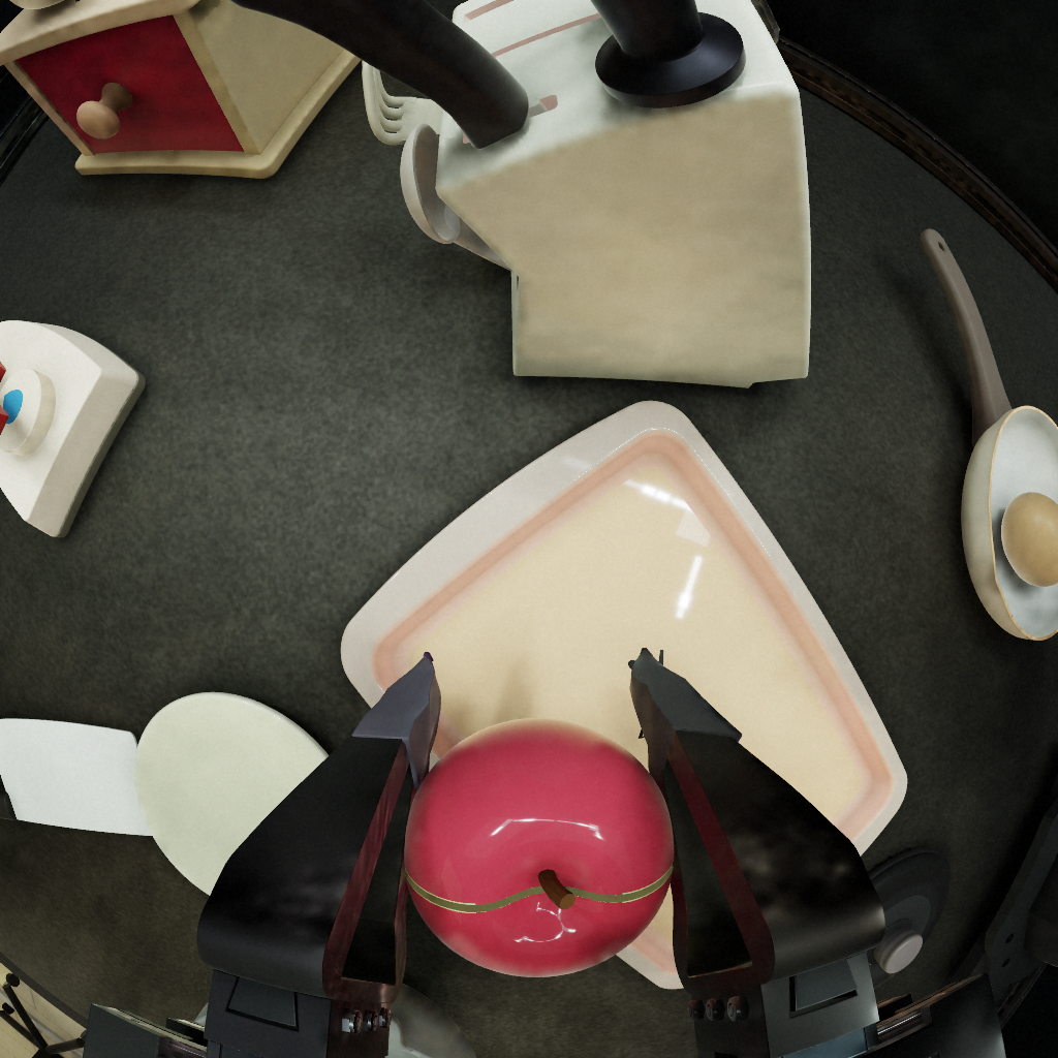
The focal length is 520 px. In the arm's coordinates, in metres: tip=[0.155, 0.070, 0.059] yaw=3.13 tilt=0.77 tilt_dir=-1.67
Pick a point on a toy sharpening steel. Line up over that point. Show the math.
Toy sharpening steel: at (666, 45)
Going straight down, the gripper lands at: (518, 631)
Offset right in the image ≈ 0.012 m
Offset up in the image ≈ 0.094 m
Image right, in the arm's axes = (cos(yaw), sin(yaw)) = (cos(3.13), sin(3.13)) = (-1.000, 0.012)
Image up, in the arm's axes = (-sin(yaw), cos(yaw)) = (-0.012, -1.000)
Move = offset right × image right + offset up × image up = 0.012 × (-1.000, 0.012) + 0.094 × (-0.012, -1.000) = (-0.013, -0.094) m
Target = tip + move = (0.155, 0.070) + (-0.013, -0.094) = (0.142, -0.024) m
Length of the move = √((-0.013)² + (-0.094)²) = 0.095 m
Already lined up (within 0.02 m)? 0.095 ≥ 0.02, so no
